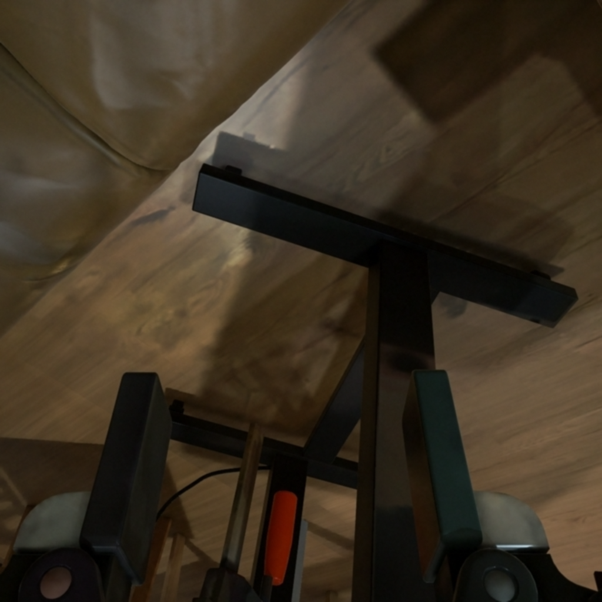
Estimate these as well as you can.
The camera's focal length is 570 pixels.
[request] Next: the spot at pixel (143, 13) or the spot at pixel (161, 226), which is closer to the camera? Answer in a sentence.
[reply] Between the spot at pixel (143, 13) and the spot at pixel (161, 226), the lens is nearest to the spot at pixel (143, 13).
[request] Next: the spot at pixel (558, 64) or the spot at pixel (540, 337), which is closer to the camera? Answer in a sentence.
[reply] Between the spot at pixel (558, 64) and the spot at pixel (540, 337), the lens is nearest to the spot at pixel (558, 64).
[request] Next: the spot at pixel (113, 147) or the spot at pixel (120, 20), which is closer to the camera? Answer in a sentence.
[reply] Between the spot at pixel (113, 147) and the spot at pixel (120, 20), the lens is nearest to the spot at pixel (120, 20).
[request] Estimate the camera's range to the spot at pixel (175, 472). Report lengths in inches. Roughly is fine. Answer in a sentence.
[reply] The estimated depth of the spot at pixel (175, 472) from the camera is 66 in.
